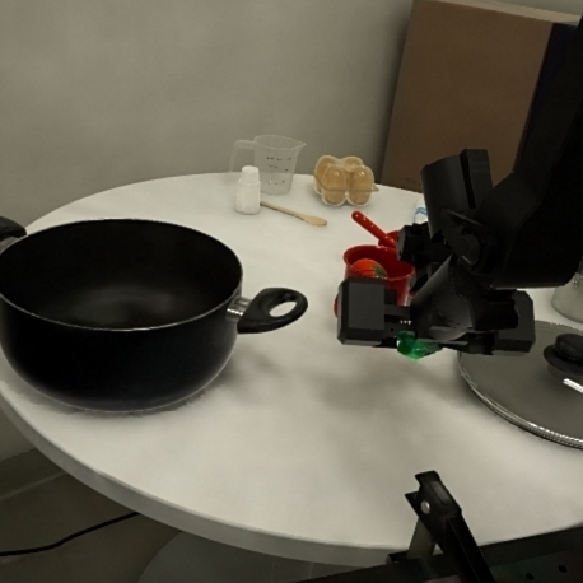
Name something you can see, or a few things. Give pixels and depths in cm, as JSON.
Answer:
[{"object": "white shaker", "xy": [248, 199], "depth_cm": 109.8}, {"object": "food package", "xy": [343, 177], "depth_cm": 115.6}, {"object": "black pot", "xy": [103, 294], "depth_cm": 80.1}, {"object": "clear measuring jug", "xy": [279, 163], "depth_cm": 116.8}]

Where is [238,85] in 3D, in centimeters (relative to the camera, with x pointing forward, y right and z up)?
(144.6, -11.2, 43.6)

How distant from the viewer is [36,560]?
135.7 centimetres

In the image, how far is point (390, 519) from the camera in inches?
21.72

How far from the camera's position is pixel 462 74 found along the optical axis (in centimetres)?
153.1

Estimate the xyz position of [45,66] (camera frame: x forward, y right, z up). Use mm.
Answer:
(1168, -419, 382)

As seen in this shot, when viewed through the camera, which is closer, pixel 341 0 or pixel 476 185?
pixel 476 185

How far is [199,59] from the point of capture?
135.7 centimetres

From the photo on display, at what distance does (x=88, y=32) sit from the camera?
3.912 ft

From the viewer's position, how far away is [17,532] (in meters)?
1.41

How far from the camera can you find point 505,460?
634 mm

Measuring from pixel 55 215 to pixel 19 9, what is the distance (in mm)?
358

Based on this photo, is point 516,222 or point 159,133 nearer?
point 516,222

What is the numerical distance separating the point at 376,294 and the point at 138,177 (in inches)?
34.89

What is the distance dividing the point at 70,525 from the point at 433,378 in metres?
1.03

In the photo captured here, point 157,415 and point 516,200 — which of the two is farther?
point 157,415

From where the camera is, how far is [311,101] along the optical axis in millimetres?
1601

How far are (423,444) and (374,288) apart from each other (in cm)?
16.2
